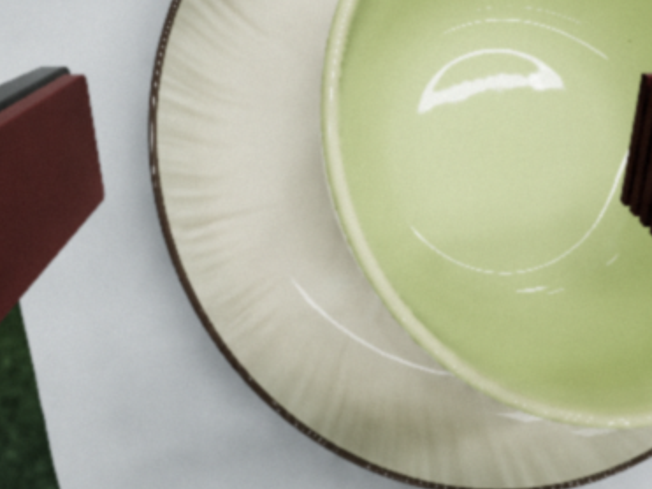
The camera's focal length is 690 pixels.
| the spot at pixel <637, 124> camera depth | 107 mm |
| viewer distance to the spot at pixel <380, 356> | 191 mm |
| the spot at pixel <174, 440> depth estimate | 192 mm |
| camera depth of the spot at pixel <23, 338> | 759 mm |
| the spot at pixel <239, 345> camera depth | 168 mm |
| camera-to-spot at pixel <167, 468> distance | 192 mm |
| the spot at pixel <454, 153> distance from lens | 187 mm |
